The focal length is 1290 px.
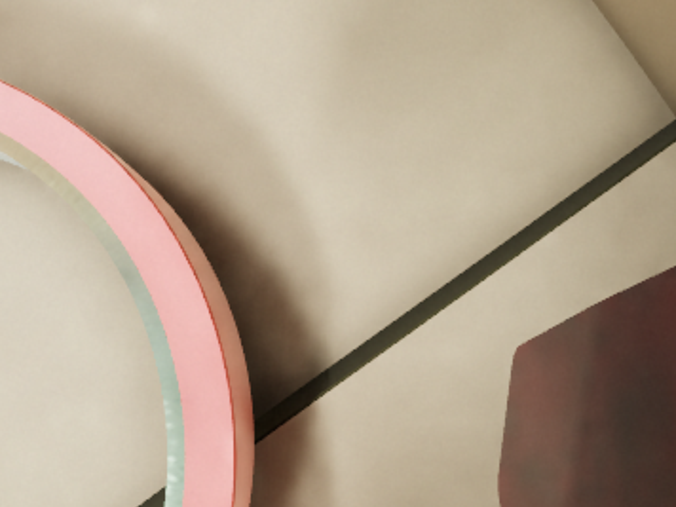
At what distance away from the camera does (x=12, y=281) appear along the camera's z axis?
16.2 cm

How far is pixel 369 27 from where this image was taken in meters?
0.17

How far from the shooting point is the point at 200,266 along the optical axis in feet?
0.47

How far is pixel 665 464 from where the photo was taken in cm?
5.5

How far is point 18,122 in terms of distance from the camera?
13.7 centimetres

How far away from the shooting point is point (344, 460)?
0.527 feet

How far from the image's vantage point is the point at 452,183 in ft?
0.55

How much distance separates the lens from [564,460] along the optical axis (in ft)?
0.23
